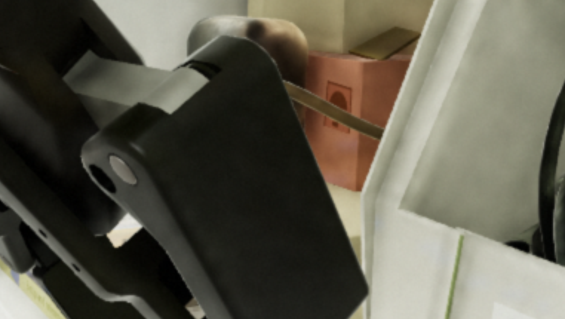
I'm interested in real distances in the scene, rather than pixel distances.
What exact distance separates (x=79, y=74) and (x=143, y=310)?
0.163 feet

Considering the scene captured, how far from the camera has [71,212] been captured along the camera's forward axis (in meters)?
0.159

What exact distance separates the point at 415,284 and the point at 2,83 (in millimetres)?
198

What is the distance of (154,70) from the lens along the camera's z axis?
13.5 cm

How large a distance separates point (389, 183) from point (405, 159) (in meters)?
0.011

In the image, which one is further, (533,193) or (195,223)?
(533,193)

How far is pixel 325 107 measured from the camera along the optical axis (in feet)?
1.403

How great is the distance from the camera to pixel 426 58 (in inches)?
13.09

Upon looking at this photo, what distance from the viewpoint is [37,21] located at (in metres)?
0.138

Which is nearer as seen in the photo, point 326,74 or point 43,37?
point 43,37

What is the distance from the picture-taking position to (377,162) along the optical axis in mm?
329

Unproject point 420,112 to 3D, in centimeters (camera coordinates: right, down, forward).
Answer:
(5.3, -1.8, 32.9)

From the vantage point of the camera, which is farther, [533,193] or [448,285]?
[533,193]

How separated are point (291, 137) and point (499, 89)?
0.214 m

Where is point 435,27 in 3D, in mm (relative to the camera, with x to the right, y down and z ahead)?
(59, -51, 332)

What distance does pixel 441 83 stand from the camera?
1.065ft

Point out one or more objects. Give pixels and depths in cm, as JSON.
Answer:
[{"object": "cord", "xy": [346, 120], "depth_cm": 43.4}]

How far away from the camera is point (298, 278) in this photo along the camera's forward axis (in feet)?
0.469
